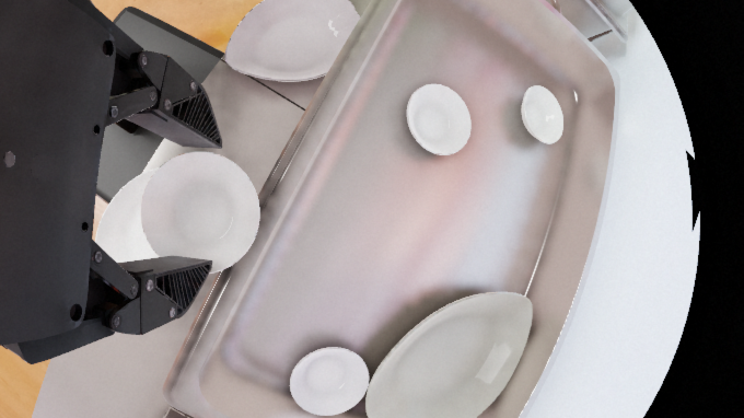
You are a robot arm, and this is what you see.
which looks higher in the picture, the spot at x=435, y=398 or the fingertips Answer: the fingertips
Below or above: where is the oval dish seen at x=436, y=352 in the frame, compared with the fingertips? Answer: below
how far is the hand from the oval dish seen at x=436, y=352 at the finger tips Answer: approximately 26.3cm
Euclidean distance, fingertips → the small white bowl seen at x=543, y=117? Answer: approximately 39.3cm
